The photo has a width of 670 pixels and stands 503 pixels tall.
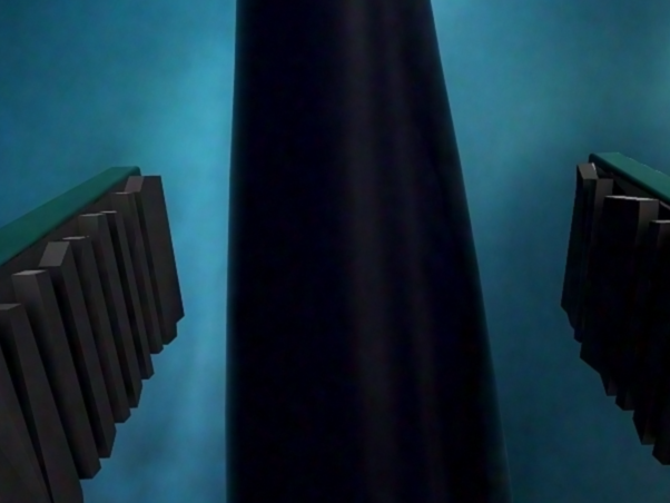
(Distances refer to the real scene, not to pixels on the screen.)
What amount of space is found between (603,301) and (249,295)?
0.144 feet

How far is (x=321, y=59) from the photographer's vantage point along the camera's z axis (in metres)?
0.074

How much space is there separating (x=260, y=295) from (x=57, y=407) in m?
0.025

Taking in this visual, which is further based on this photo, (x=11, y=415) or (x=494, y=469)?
(x=494, y=469)

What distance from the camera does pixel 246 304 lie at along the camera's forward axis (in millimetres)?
71

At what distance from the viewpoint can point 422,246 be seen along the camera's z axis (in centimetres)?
6.8

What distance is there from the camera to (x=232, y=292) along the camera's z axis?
2.95 inches

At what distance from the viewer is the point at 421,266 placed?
0.219 ft

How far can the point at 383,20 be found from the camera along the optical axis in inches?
3.05

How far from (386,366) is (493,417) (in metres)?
0.018

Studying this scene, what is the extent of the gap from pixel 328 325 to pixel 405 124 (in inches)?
1.16

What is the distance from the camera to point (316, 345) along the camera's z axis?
64mm

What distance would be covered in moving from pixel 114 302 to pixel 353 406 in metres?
0.029

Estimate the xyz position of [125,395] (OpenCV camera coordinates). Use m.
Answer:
(-0.024, 0.017, 0.064)

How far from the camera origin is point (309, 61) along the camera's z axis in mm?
75

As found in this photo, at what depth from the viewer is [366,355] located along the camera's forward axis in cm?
6.2

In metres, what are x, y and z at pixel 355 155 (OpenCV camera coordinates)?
(0.003, -0.012, 0.069)

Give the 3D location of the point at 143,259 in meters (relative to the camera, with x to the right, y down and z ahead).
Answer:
(-0.024, 0.001, 0.070)

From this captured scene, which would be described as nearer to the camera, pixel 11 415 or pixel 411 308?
pixel 11 415

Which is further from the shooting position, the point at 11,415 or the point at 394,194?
the point at 394,194
